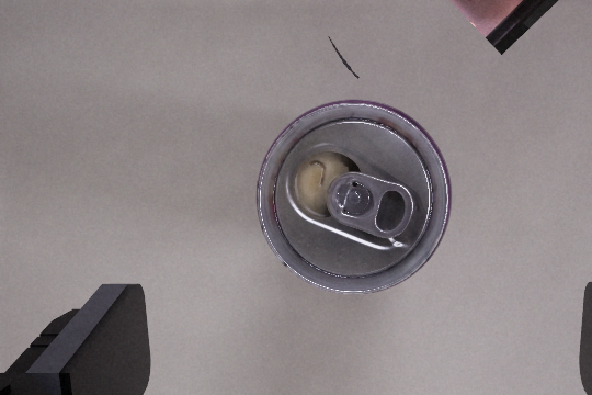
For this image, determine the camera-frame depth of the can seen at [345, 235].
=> Measured from the camera, the can seen at [345, 235] is 214 mm away.
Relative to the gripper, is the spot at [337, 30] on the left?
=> yes
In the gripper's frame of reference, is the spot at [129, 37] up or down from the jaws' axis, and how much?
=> For the arm to point straight at the spot at [129, 37], its up/down shift in the gripper's own frame is 37 mm up.
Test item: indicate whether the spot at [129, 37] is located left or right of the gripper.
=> With respect to the fingers, the spot at [129, 37] is located on the left.
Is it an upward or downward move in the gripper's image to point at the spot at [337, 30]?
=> From the wrist cam's viewpoint, getting the tool on the spot at [337, 30] means going up.
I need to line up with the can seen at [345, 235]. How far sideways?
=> Seen from the wrist camera, the can seen at [345, 235] is offset from the fingertips by 5 mm left.
